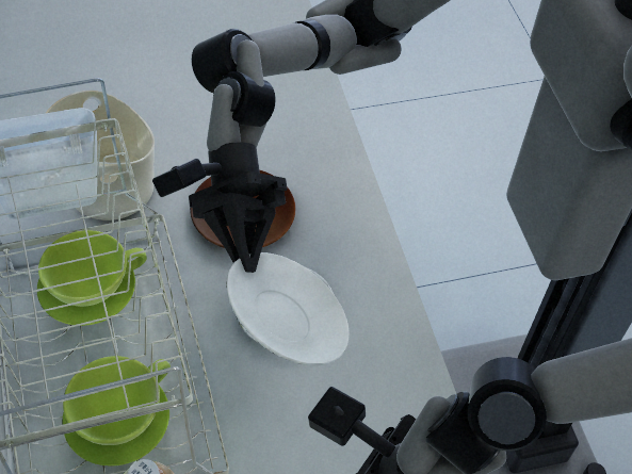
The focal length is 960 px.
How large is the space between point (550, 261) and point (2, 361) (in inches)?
28.20

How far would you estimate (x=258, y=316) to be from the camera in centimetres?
106.1

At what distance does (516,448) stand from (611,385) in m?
0.095

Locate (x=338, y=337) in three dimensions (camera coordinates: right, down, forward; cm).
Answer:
(2.5, 11.4, 109.2)

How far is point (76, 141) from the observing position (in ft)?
3.849

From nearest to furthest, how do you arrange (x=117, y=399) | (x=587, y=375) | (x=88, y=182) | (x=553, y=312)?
(x=587, y=375)
(x=117, y=399)
(x=88, y=182)
(x=553, y=312)

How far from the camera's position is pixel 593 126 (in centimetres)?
104.9

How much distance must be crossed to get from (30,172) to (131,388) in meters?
0.297

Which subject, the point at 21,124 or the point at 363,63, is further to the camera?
the point at 363,63

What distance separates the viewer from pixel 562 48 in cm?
107.9

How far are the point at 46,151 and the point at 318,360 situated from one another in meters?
0.435

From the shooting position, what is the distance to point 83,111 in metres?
1.224

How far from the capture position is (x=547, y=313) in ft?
5.329

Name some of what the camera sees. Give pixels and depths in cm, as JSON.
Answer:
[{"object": "large white plate", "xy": [288, 301], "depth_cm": 110.7}]

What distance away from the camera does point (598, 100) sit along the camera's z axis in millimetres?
1024

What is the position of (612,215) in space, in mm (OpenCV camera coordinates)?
(372, -27, 1209)

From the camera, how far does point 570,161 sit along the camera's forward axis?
1171 millimetres

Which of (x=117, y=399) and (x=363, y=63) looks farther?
(x=363, y=63)
